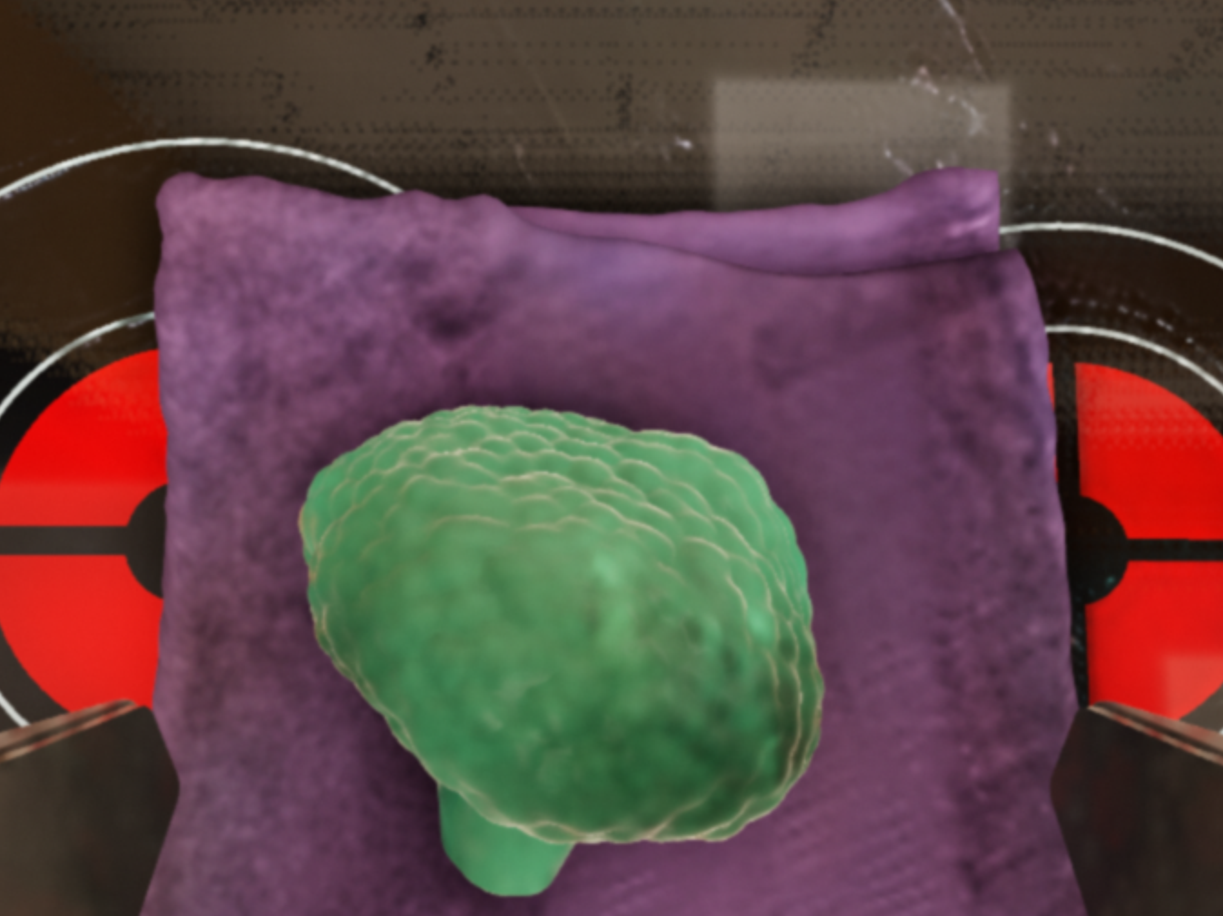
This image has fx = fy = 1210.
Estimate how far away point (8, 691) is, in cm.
15.3
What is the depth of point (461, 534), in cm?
9.8
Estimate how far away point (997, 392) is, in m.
0.137
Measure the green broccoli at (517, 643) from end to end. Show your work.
Actual span ≈ 4.3 cm
Opposite edges: (358, 689), (803, 562)
Span in pixels = √((803 − 358)² + (689 − 562)²) = 463 px
